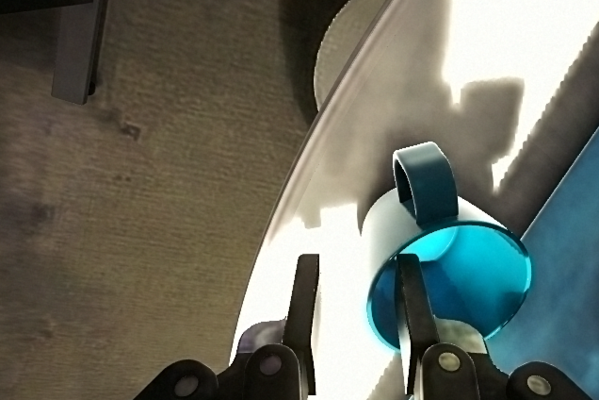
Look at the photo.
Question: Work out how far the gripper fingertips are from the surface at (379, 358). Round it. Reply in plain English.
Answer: The gap is 4 inches.

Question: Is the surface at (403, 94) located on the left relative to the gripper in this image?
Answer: no

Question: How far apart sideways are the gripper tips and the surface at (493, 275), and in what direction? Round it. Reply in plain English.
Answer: From here, 2 inches right.

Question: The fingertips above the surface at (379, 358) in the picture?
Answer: Yes.

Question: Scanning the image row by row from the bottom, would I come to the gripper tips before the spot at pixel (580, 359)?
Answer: No.

